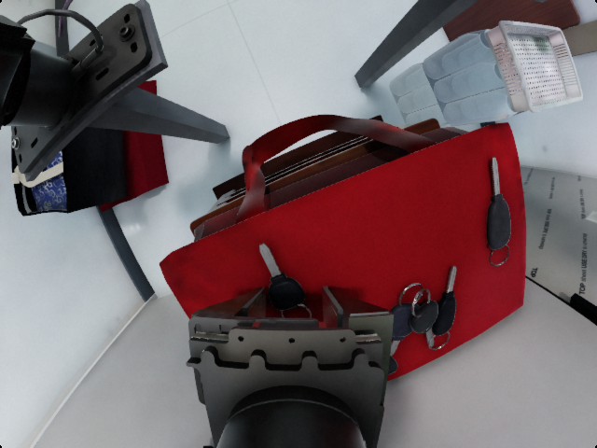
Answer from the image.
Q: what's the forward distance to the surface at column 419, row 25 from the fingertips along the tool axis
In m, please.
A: 0.082 metres
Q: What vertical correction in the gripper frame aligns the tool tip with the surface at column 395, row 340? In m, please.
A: Down: 0.042 metres
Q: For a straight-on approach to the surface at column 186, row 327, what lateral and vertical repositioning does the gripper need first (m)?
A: Left: 0.251 metres, down: 0.157 metres
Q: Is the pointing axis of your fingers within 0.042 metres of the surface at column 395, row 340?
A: No
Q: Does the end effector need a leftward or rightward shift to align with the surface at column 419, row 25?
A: Right
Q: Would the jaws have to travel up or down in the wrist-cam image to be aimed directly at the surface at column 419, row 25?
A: Up
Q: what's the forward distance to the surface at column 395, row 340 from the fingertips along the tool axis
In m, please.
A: 0.015 metres
